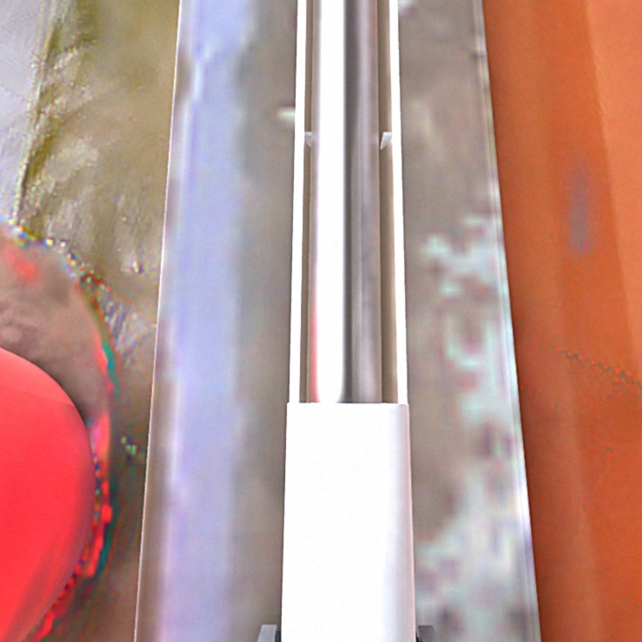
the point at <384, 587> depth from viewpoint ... 5.3 inches
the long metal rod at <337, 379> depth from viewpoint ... 5.8 inches
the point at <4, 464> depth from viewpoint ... 10.0 inches
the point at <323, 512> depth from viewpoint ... 5.4 inches
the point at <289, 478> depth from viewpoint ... 5.8 inches
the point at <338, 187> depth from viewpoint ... 6.1 inches
